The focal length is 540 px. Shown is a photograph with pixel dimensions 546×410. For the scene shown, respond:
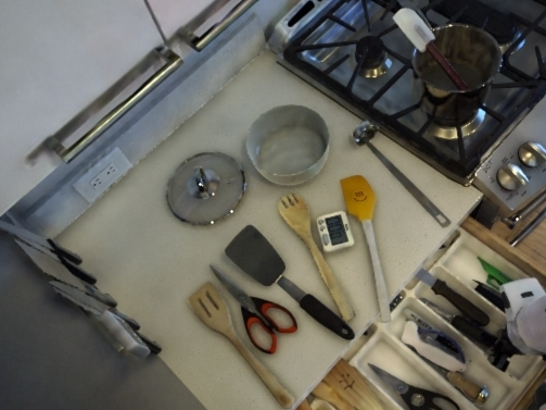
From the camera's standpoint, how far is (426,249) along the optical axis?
1.035 meters

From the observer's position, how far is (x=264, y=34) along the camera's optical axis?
1327 millimetres

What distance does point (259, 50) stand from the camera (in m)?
1.321

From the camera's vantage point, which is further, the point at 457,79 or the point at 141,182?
the point at 141,182

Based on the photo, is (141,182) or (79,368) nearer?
(79,368)

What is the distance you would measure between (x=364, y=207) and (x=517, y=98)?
44.1 cm

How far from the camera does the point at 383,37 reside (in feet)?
4.353

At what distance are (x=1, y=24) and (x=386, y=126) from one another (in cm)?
83.0

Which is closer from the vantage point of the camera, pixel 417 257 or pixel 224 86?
pixel 417 257

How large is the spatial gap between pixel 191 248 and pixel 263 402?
1.143 feet

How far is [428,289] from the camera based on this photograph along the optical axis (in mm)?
1153

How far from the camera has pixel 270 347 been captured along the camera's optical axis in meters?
1.002

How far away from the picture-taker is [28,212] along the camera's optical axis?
110.7 cm

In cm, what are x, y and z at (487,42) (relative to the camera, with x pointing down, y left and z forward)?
(-32.2, -42.8, 106.7)

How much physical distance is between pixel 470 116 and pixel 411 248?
13.36 inches

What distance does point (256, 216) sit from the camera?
113.0cm

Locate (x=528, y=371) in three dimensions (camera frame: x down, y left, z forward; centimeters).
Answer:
(32.8, -50.4, 103.2)
